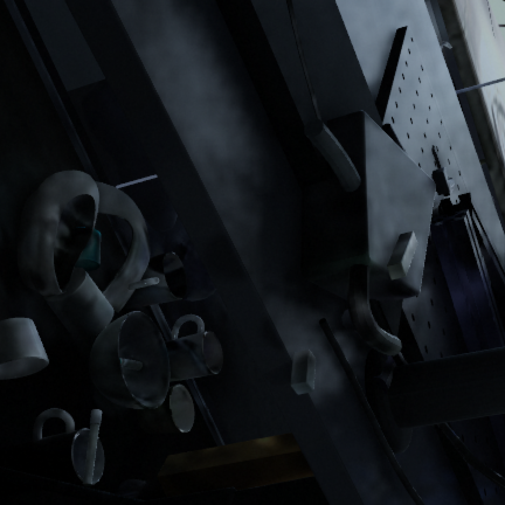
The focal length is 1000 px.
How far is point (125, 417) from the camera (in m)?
1.890
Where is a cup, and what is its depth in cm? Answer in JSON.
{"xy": [12, 338], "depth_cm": 152.5}
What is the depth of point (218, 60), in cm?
44.8
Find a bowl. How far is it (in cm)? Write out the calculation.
Pixel: (145, 385)
Endpoints: (129, 312), (129, 407)
Size in pixels = 407 - 312 = 95 px
Real size ~ 17.0 cm
Distance from the camera = focal length * real size / size in pixels = 1000 * 17.0 / 95 = 178.9 cm
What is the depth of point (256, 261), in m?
0.436
